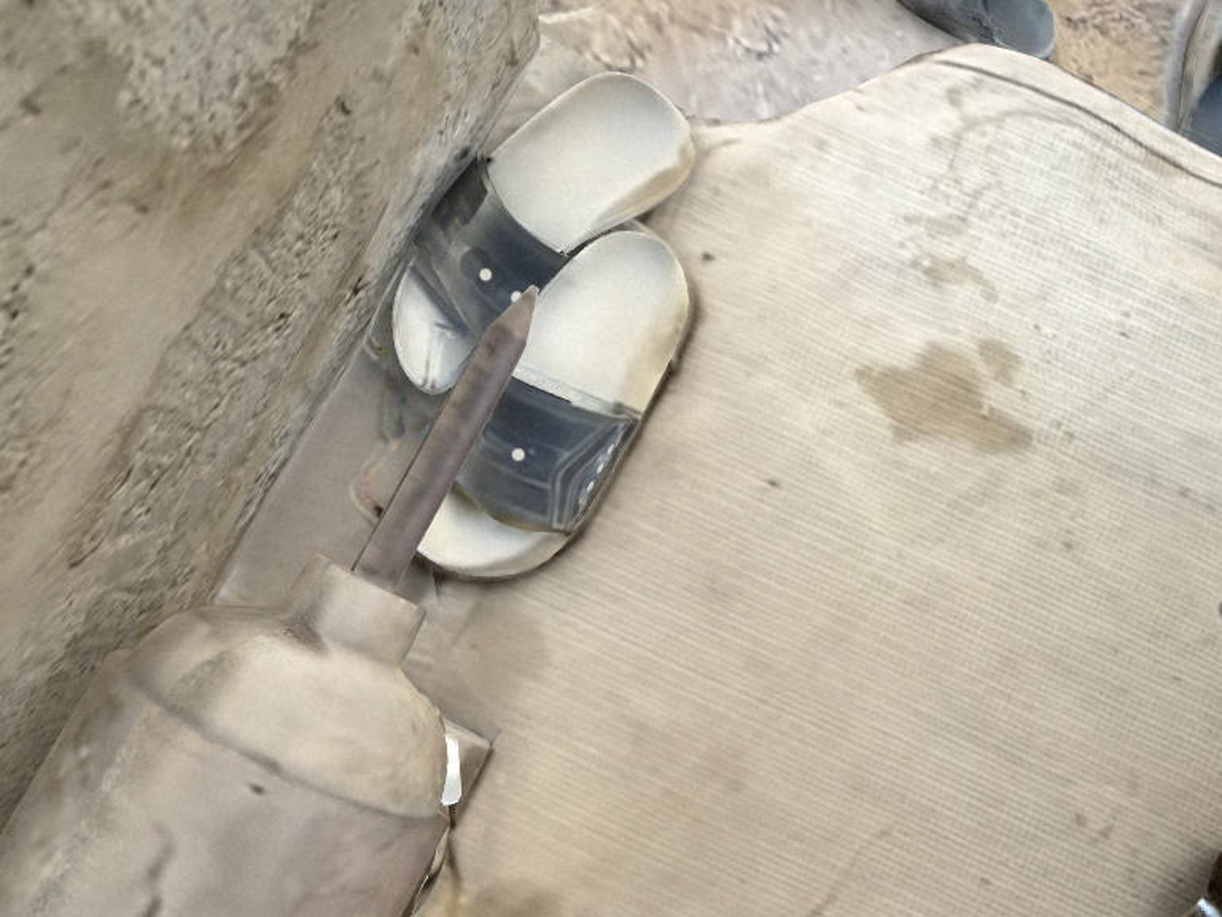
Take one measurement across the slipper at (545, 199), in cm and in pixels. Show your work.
True size ≈ 22.4 cm
Edge pixels: (393, 332), (664, 96)
Apparent size = sqrt((664 - 393)^2 + (332 - 96)^2) = 359 px
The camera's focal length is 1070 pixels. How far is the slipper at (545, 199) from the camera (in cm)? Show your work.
Distance = focal length * true size / apparent size = 1070 * 22.4 / 359 = 66.8 cm
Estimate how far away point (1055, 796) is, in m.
0.636
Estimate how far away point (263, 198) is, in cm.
43.3
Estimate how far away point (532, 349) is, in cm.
64.4
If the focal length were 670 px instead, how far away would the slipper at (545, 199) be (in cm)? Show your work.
Distance = focal length * true size / apparent size = 670 * 22.4 / 359 = 41.8 cm
